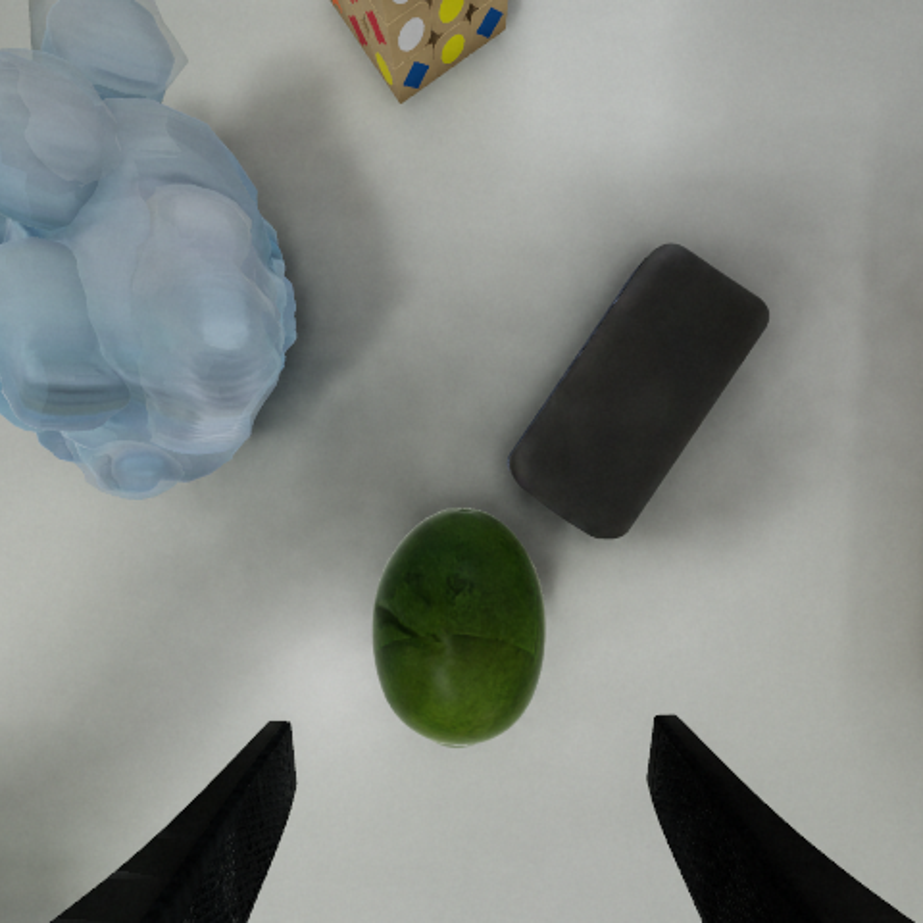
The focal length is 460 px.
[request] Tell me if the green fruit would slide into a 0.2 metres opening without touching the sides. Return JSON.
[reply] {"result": true}
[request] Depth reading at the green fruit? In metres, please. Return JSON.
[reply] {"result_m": 0.14}
